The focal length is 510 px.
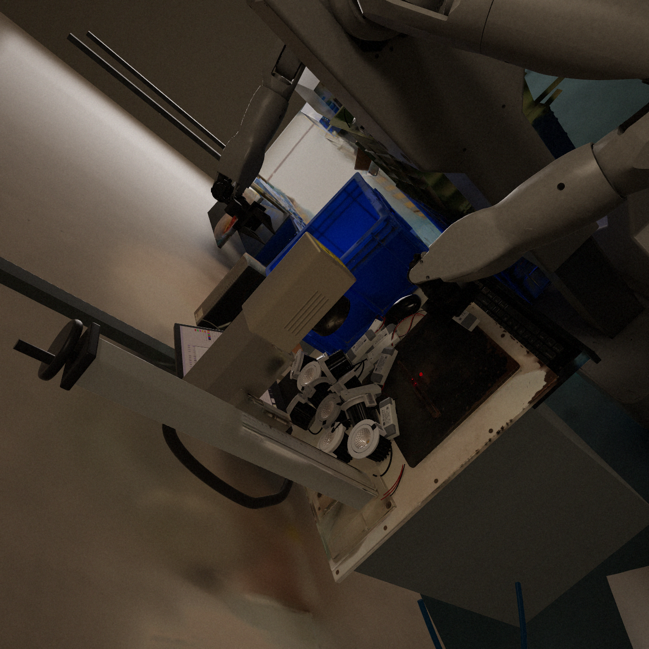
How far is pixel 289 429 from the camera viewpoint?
1.21 metres

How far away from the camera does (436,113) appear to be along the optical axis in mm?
938

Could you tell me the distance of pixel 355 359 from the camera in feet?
4.25

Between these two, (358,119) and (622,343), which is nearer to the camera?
(358,119)

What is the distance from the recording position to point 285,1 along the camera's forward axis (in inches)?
30.74

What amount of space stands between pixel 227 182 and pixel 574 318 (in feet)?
3.74

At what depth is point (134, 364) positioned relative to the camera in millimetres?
775

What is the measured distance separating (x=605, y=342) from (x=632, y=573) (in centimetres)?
61.9

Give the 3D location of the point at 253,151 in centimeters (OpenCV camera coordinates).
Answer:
(-20.8, -50.3, 147.2)

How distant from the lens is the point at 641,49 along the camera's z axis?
1.905 ft

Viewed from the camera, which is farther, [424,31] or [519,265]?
[519,265]

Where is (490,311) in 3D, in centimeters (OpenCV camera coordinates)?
(38.2, -3.0, 116.6)

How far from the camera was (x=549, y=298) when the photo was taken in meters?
1.67

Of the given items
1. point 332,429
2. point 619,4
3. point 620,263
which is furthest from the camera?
point 620,263

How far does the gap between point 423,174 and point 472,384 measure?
24.25 inches

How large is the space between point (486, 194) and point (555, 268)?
309 mm

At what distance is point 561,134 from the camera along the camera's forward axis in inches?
57.01
